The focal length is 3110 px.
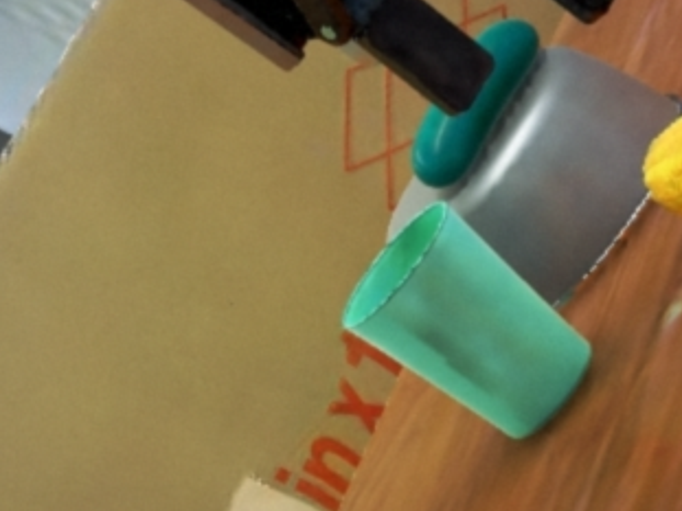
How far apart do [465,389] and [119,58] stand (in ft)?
1.062

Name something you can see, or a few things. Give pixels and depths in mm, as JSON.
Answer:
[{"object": "turquoise cup", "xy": [498, 323], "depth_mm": 956}]

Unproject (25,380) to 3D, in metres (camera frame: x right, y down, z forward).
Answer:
(-0.114, 0.045, 1.117)

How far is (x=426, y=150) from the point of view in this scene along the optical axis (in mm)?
1042

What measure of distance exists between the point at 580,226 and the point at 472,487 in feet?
0.331

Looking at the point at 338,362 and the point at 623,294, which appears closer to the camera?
the point at 623,294

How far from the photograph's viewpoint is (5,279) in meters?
1.142

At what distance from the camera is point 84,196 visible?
118.5cm

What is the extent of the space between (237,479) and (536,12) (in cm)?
33.4

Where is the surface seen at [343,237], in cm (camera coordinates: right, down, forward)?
(0.1, -0.7, 123.5)

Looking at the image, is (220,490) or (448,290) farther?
(220,490)

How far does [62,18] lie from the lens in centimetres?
238.3

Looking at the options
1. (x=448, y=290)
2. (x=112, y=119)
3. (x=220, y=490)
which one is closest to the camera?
(x=448, y=290)

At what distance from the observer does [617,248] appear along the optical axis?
3.392ft

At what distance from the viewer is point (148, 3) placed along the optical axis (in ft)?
4.146

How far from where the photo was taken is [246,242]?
1.210m

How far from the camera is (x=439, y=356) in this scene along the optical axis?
0.957 metres

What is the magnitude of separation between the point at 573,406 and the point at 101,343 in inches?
9.57
